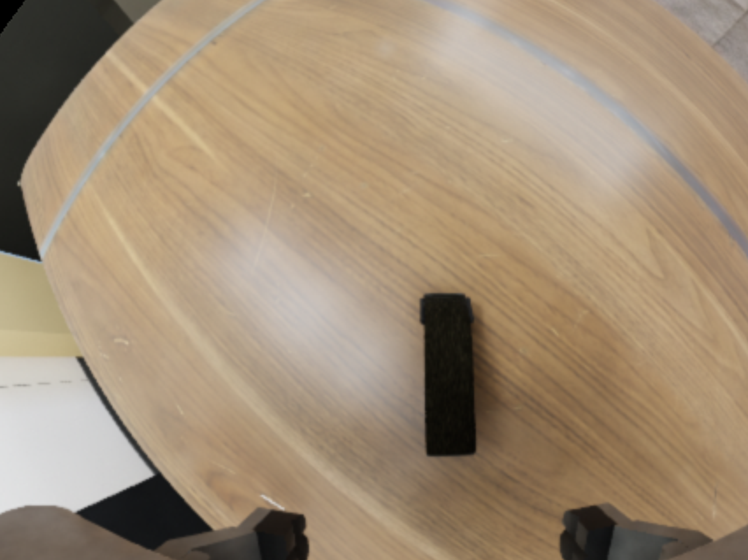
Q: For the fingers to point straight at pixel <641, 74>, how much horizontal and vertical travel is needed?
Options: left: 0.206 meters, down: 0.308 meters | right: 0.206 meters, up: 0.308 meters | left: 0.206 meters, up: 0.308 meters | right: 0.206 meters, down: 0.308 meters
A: right: 0.206 meters, up: 0.308 meters
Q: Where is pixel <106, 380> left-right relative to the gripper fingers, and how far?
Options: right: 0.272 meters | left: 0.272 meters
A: left: 0.272 meters
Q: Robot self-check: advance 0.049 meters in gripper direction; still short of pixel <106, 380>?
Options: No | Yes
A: Yes
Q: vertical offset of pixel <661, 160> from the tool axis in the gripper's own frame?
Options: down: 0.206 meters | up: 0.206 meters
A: up: 0.206 meters
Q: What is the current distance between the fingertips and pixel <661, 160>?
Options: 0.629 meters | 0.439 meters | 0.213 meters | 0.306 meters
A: 0.306 meters
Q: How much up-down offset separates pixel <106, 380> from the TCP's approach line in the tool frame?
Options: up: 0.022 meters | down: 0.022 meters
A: up: 0.022 meters
